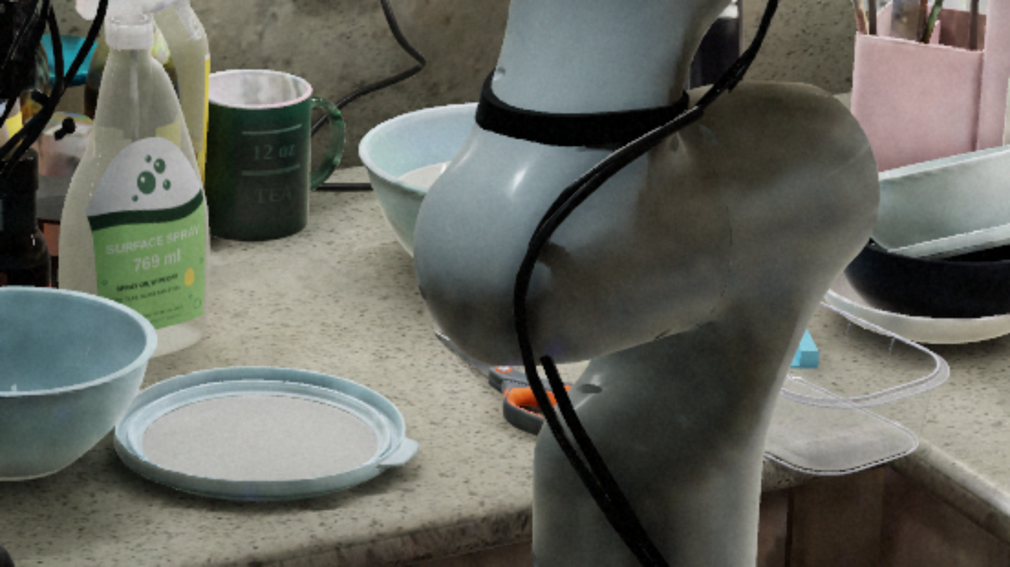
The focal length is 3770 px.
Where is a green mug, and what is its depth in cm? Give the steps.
Location: (275, 161)
Endpoints: (270, 241), (279, 71)
Size in the image = √((279 - 270)² + (241 - 71)²) = 170 px
True size ≈ 13.3 cm
Depth = focal length · true size / size in the image = 3770 · 13.3 / 170 = 294.9 cm
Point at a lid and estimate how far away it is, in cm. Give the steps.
Location: (326, 425)
Endpoints: (113, 433), (404, 433)
Size in the image = 404 - 113 = 291 px
True size ≈ 19.0 cm
Depth = focal length · true size / size in the image = 3770 · 19.0 / 291 = 246.2 cm
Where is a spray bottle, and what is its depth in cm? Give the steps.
Location: (143, 145)
Endpoints: (64, 202), (206, 202)
Size in the image = 206 - 64 = 142 px
True size ≈ 9.9 cm
Depth = focal length · true size / size in the image = 3770 · 9.9 / 142 = 262.8 cm
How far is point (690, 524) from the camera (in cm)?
179.4
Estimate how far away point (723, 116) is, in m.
1.783
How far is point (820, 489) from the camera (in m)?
2.568
